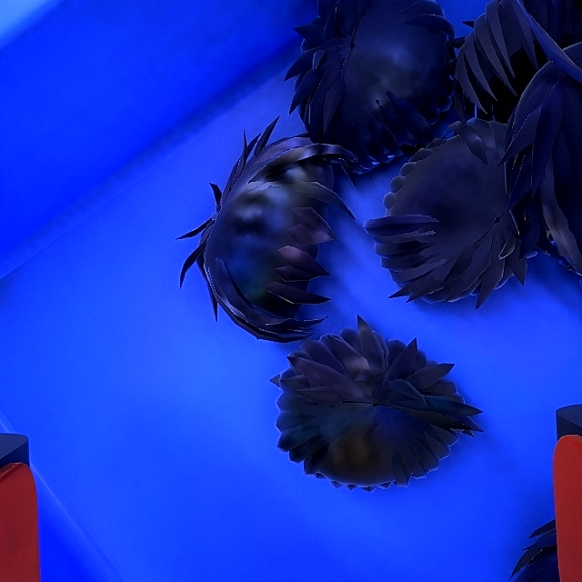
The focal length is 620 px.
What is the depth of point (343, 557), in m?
0.220
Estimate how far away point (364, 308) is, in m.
0.213
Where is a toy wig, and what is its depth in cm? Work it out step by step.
Position in the image: (323, 380)
Opposite edges: (310, 339), (423, 477)
Size in pixels = √((423 − 310)² + (477 − 339)²) = 178 px
True size ≈ 5.3 cm
Depth = focal length × true size ÷ size in pixels = 620 × 5.3 ÷ 178 = 18.5 cm
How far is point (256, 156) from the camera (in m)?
0.188
